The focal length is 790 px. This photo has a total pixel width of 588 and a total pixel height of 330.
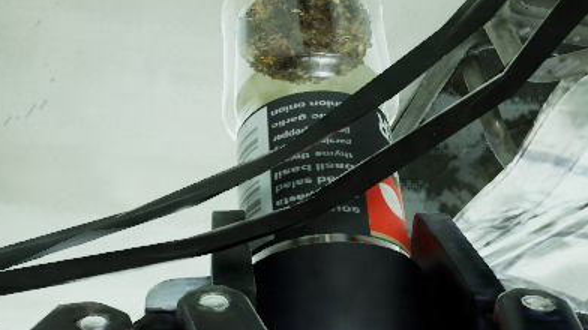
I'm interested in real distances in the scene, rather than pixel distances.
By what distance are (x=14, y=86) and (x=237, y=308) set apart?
19.4 cm

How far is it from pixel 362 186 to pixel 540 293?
1.31 inches

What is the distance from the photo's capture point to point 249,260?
0.463 feet

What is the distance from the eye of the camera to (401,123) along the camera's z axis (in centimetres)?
31.1

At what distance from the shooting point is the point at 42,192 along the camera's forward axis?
1.114 feet

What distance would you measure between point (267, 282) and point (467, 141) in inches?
9.18

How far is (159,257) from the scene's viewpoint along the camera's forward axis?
0.451 feet

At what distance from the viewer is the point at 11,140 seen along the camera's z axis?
12.12 inches

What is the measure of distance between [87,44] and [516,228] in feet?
0.56

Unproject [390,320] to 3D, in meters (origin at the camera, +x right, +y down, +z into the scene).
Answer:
(0.017, 0.028, 0.144)

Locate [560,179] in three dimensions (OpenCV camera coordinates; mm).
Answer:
(90, 5, 282)

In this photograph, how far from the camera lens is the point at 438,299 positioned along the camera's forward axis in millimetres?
153

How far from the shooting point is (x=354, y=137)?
0.556 ft

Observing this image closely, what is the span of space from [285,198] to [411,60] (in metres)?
0.04

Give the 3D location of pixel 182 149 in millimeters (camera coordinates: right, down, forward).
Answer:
(-46, -6, 320)

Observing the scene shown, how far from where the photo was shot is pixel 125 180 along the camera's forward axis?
336 mm

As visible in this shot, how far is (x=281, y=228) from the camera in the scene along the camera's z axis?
0.14 meters
